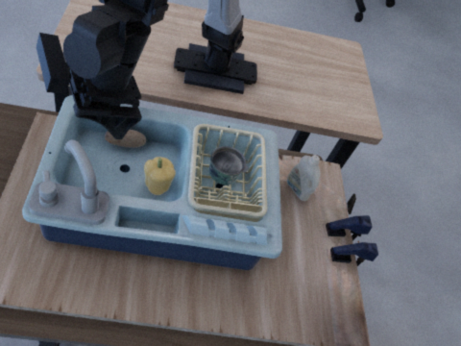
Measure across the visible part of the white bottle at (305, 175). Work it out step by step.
Real size ≈ 5.7 cm
Edge pixels: (294, 165), (317, 185)
Size in pixels = sqrt((317 - 294)^2 + (185 - 165)^2) = 30 px
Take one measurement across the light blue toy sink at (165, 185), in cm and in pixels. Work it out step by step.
Real size ≈ 39.1 cm
Edge pixels: (39, 164), (280, 205)
Size in pixels = sqrt((280 - 39)^2 + (205 - 164)^2) = 244 px
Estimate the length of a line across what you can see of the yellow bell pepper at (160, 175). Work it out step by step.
Real size ≈ 4.9 cm
Edge pixels: (145, 175), (174, 175)
Size in pixels = 174 - 145 = 29 px
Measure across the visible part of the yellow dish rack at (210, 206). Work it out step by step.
Real size ≈ 13.0 cm
Edge pixels: (190, 169), (265, 175)
Size in pixels = sqrt((265 - 190)^2 + (175 - 169)^2) = 75 px
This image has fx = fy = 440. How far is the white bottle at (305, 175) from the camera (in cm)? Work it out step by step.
Depth = focal length * real size / size in pixels = 440 * 5.7 / 30 = 83.6 cm
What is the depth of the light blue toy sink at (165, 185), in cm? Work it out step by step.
Depth = focal length * real size / size in pixels = 440 * 39.1 / 244 = 70.5 cm
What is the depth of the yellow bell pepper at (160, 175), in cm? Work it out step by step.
Depth = focal length * real size / size in pixels = 440 * 4.9 / 29 = 74.3 cm
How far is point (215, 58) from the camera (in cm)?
100.3
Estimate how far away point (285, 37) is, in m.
1.204
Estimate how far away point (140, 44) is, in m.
0.588
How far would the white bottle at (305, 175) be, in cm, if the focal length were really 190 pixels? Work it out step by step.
Depth = focal length * real size / size in pixels = 190 * 5.7 / 30 = 36.1 cm
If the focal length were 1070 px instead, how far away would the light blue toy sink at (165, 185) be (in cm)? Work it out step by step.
Depth = focal length * real size / size in pixels = 1070 * 39.1 / 244 = 171.5 cm
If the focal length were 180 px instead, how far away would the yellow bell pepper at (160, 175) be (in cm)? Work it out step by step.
Depth = focal length * real size / size in pixels = 180 * 4.9 / 29 = 30.4 cm
